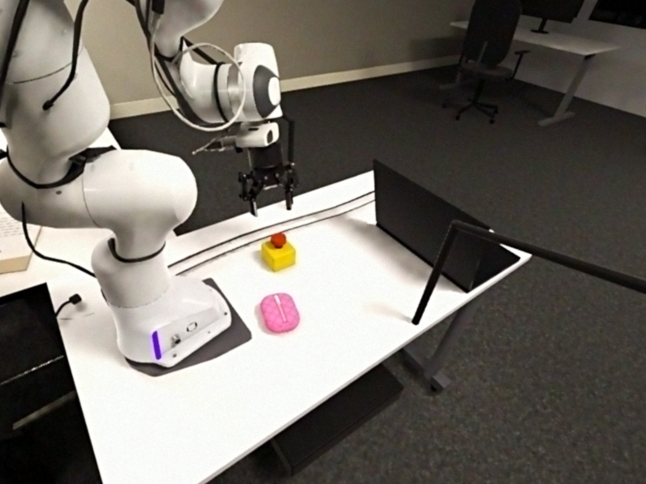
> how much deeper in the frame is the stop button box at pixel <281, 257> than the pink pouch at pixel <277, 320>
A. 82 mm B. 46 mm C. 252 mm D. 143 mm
D
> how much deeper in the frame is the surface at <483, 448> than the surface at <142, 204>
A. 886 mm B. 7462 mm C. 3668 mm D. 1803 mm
A
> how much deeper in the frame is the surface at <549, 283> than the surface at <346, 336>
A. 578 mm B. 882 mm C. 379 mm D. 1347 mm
D
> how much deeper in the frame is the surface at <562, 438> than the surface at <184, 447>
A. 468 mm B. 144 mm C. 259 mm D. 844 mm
D
